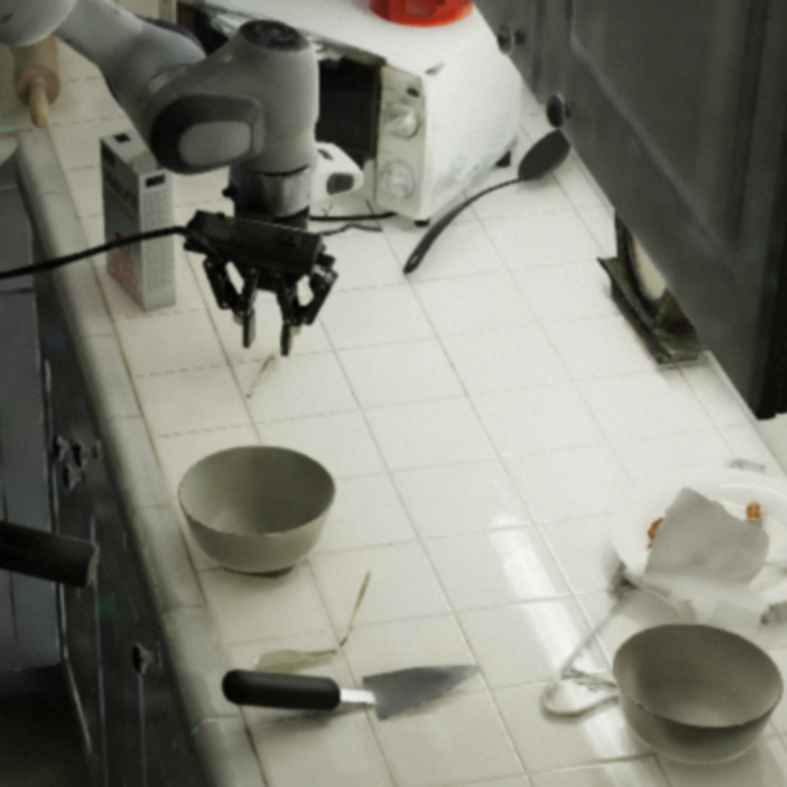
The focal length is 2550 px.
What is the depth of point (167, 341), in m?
2.668
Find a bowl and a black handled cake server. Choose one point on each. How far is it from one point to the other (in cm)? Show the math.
Bowl: pixel (712, 677), depth ~ 218.9 cm
Black handled cake server: pixel (279, 689), depth ~ 215.6 cm
Offset across the image ~ 37.3 cm
Depth offset = 218.9 - 215.6 = 3.3 cm
Total distance = sqrt(offset across the image**2 + depth offset**2) = sqrt(37.3**2 + 3.3**2) = 37.4 cm
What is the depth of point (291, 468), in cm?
239.7
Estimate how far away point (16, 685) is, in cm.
363.7
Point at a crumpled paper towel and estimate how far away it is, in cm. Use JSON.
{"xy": [706, 548], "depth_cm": 228.1}
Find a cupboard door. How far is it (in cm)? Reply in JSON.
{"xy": [695, 157], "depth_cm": 173.8}
